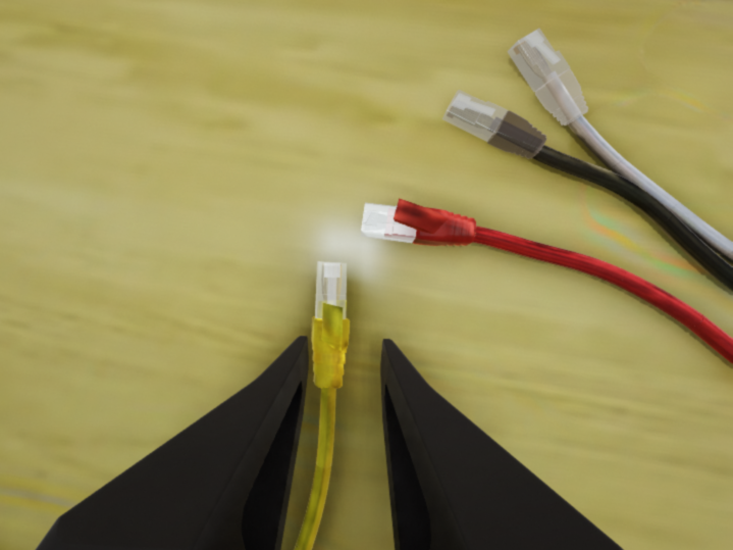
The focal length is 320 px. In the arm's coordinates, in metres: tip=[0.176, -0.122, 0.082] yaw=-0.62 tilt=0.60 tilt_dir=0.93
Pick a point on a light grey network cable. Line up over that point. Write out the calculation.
Light grey network cable: pixel (726, 249)
Where the gripper would land: (344, 349)
Offset right in the image ≈ 0.149 m
Offset up in the image ≈ 0.041 m
Image right, in the arm's axes = (cos(yaw), sin(yaw)) = (cos(-0.62), sin(-0.62)) = (0.814, -0.581)
Image up, in the arm's axes = (-sin(yaw), cos(yaw)) = (0.581, 0.814)
Move = offset right × image right + offset up × image up = 0.149 × (0.814, -0.581) + 0.041 × (0.581, 0.814) = (0.145, -0.053) m
Goal = tip + move = (0.176, -0.122) + (0.145, -0.053) = (0.321, -0.175) m
Length of the move = √(0.145² + (-0.053)²) = 0.154 m
Already lined up (within 0.02 m)? 0.154 ≥ 0.02, so no
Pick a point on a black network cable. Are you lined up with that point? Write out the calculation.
Black network cable: pixel (696, 244)
Where the gripper would land: (344, 349)
Offset right in the image ≈ 0.136 m
Offset up in the image ≈ 0.043 m
Image right, in the arm's axes = (cos(yaw), sin(yaw)) = (cos(-0.62), sin(-0.62)) = (0.814, -0.581)
Image up, in the arm's axes = (-sin(yaw), cos(yaw)) = (0.581, 0.814)
Move = offset right × image right + offset up × image up = 0.136 × (0.814, -0.581) + 0.043 × (0.581, 0.814) = (0.136, -0.044) m
Goal = tip + move = (0.176, -0.122) + (0.136, -0.044) = (0.312, -0.166) m
Length of the move = √(0.136² + (-0.044)²) = 0.143 m
Lined up (within 0.02 m)? 0.143 ≥ 0.02, so no
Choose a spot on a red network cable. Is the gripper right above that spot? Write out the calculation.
Red network cable: pixel (693, 317)
Where the gripper would land: (344, 349)
Offset right in the image ≈ 0.131 m
Offset up in the image ≈ 0.015 m
Image right, in the arm's axes = (cos(yaw), sin(yaw)) = (cos(-0.62), sin(-0.62)) = (0.814, -0.581)
Image up, in the arm's axes = (-sin(yaw), cos(yaw)) = (0.581, 0.814)
Move = offset right × image right + offset up × image up = 0.131 × (0.814, -0.581) + 0.015 × (0.581, 0.814) = (0.115, -0.064) m
Goal = tip + move = (0.176, -0.122) + (0.115, -0.064) = (0.291, -0.186) m
Length of the move = √(0.115² + (-0.064)²) = 0.132 m
Lined up (within 0.02 m)? 0.132 ≥ 0.02, so no
